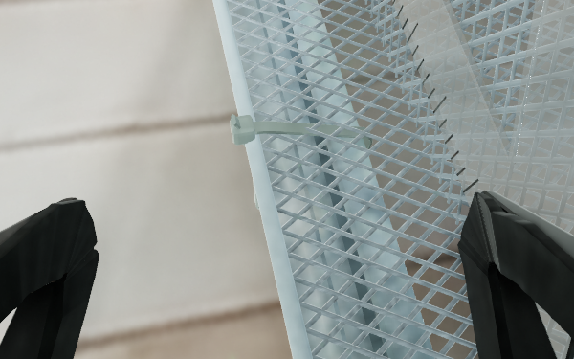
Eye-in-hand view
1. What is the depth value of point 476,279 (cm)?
The depth of point 476,279 is 9.8 centimeters.
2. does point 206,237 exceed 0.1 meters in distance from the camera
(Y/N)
Y.
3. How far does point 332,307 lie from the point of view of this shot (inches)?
From the lens, point 332,307 is about 4.7 inches away.
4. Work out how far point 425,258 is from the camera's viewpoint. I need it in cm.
From where the picture was taken, point 425,258 is about 16.7 centimeters away.
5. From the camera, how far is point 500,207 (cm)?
Seen from the camera, point 500,207 lies at a depth of 9.1 centimeters.
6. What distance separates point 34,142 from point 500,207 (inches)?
A string stretched from point 34,142 to point 500,207 would measure 6.1 inches.
